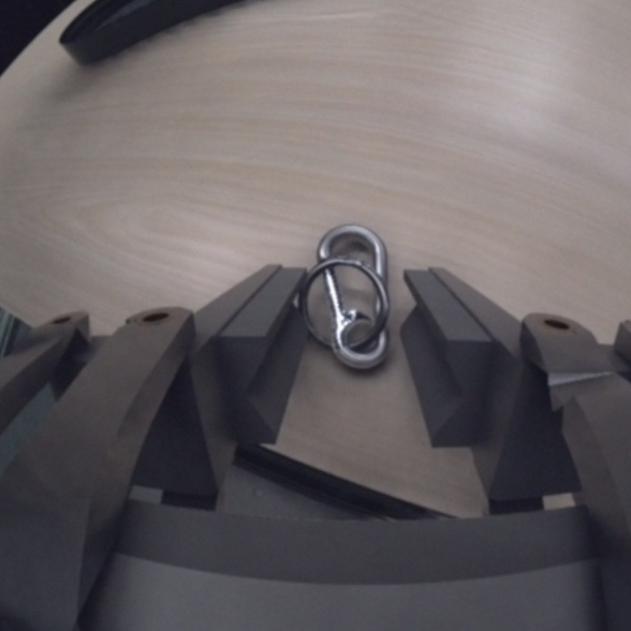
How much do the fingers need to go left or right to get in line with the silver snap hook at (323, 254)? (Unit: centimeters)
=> 1.0 centimeters to the left.
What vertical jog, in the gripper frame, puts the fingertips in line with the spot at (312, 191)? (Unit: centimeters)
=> 3.3 centimeters up.
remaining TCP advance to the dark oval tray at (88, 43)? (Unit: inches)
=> Roughly 5.7 inches.
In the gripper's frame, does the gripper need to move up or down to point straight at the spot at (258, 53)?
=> Up.
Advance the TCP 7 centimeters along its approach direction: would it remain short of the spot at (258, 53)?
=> Yes.
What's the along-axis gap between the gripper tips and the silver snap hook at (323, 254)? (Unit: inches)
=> Roughly 0.5 inches.
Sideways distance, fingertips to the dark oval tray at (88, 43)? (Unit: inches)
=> 8.2 inches to the left.
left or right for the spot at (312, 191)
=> Left.
